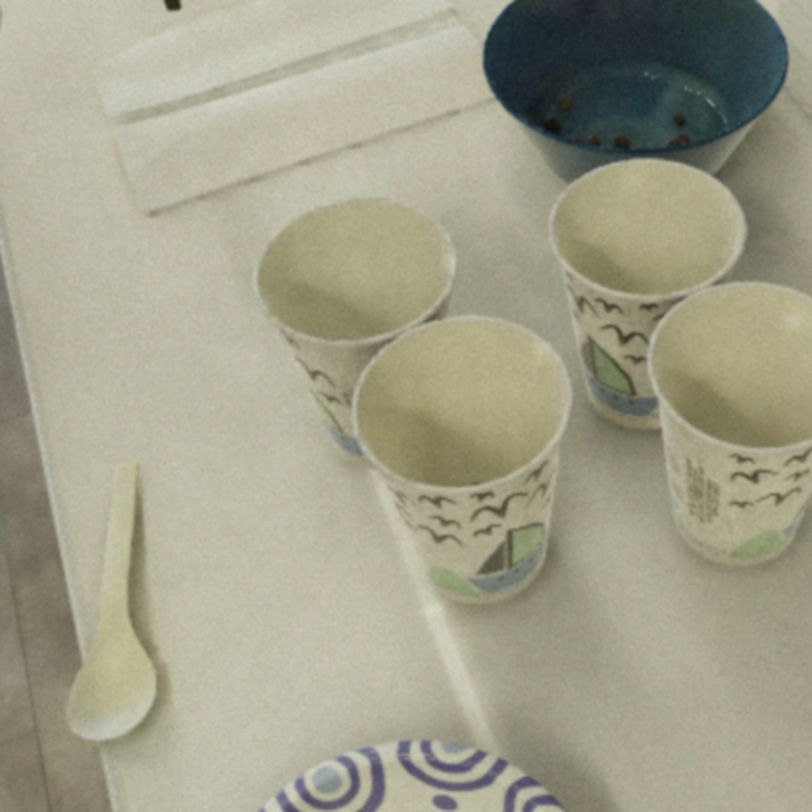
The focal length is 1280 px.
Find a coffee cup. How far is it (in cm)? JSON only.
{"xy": [623, 232], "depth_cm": 63.0}
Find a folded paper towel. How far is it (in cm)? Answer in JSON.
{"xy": [340, 78], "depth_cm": 81.7}
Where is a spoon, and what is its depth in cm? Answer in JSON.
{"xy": [111, 671], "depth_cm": 55.4}
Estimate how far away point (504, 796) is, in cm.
48.7
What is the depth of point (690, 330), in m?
0.557
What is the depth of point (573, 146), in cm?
68.7
